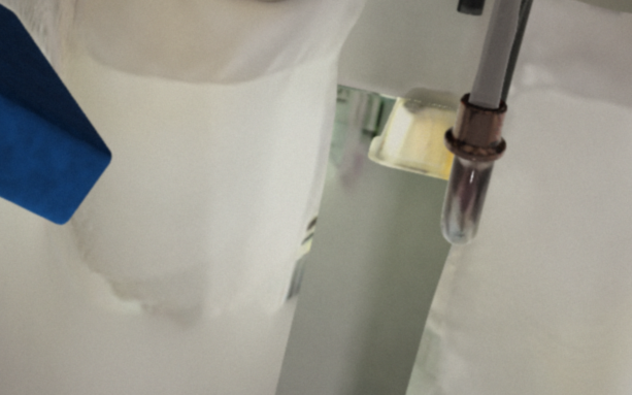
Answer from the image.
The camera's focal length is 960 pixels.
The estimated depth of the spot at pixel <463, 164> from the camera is 37 cm.
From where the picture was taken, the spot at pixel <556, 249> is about 53 cm away.
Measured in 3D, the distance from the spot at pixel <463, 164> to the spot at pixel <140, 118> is 20 cm.
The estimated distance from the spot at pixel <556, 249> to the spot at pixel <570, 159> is 5 cm.
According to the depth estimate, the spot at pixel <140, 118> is 51 cm from the camera.
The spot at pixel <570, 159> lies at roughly 52 cm from the camera.
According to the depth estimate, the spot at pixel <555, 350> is 54 cm from the camera.
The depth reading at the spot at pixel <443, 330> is 58 cm.
